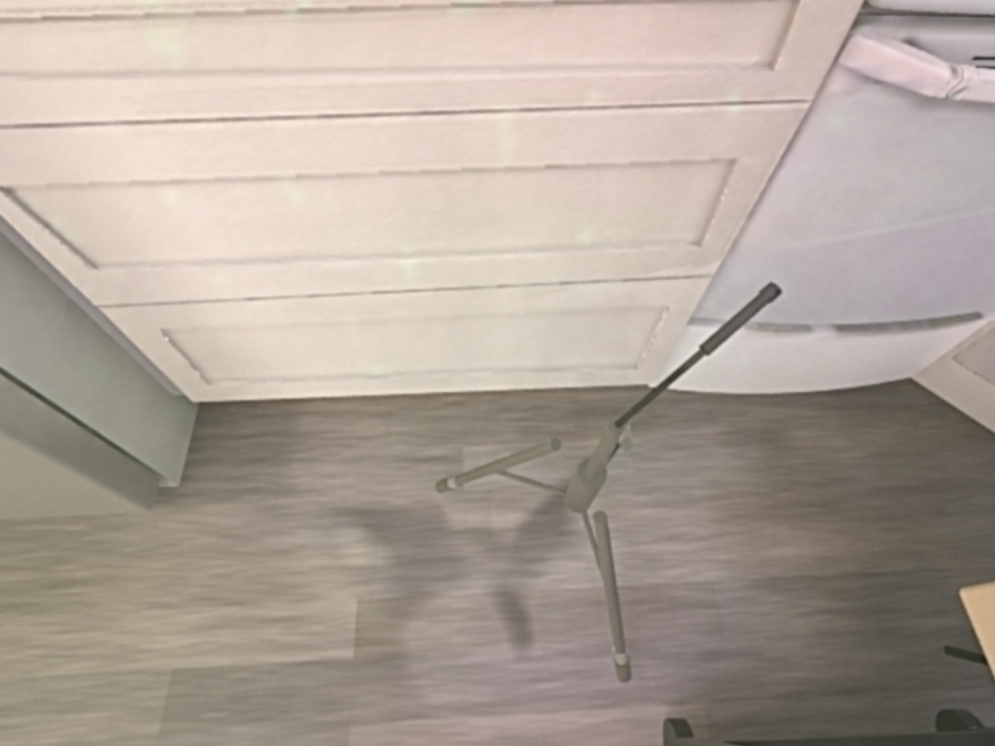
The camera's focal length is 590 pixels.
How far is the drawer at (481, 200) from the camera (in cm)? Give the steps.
Actual size: about 80.2 cm
Edge pixels: (1, 216), (761, 192)
Size in pixels = sqrt((761 - 1)^2 + (216 - 192)^2) = 760 px
Distance from the camera = focal length * actual size / size in pixels = 590 * 80.2 / 760 = 62.3 cm
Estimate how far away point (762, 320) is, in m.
0.861
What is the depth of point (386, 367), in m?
0.955
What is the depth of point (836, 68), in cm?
52.2
